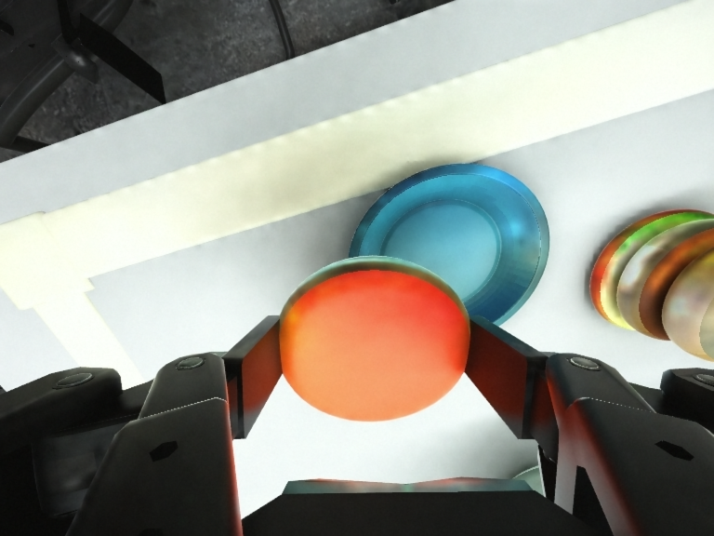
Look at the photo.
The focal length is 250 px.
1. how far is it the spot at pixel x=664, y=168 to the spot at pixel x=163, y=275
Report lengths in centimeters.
27.1 cm
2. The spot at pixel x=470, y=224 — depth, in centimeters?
13.0 cm
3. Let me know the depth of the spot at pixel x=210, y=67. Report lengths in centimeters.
76.4 cm
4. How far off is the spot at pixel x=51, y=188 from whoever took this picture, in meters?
0.126 m
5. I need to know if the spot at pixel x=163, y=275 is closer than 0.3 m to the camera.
yep
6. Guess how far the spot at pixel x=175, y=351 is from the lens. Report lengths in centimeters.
15.7 cm
